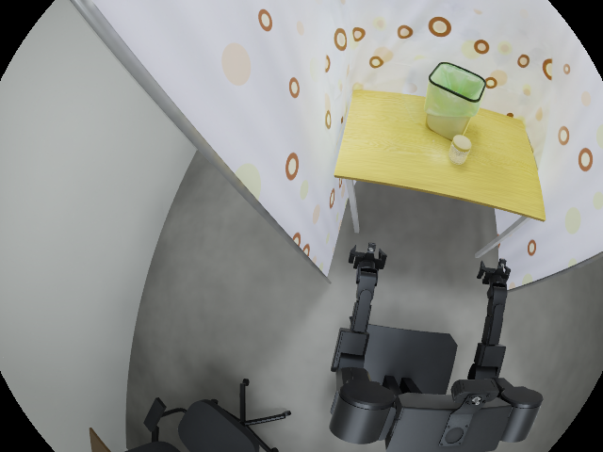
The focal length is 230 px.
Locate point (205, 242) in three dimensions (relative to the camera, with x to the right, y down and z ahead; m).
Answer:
(-0.851, 0.147, 1.929)

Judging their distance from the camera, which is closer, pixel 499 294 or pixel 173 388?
pixel 499 294

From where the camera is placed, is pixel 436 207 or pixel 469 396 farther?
pixel 436 207

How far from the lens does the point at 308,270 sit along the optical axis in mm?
1582

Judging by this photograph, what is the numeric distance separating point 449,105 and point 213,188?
207.9cm

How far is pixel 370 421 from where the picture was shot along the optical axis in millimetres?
310

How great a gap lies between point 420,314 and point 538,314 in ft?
3.296

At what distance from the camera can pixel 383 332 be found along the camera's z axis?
42.07 inches

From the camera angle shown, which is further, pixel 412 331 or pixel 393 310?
pixel 393 310

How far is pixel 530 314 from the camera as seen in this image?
0.963m

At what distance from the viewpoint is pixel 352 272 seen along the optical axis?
149.3 cm

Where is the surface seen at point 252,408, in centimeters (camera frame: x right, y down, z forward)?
(-35.5, 130.8, 126.6)

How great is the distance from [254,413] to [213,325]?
0.760 m

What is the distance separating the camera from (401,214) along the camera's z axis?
155.1 cm

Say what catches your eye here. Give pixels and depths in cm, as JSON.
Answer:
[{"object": "trash bin", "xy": [443, 100], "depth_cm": 69.4}]

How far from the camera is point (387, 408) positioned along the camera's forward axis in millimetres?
323

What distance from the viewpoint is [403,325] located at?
4.141 feet

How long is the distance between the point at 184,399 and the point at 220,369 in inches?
21.36
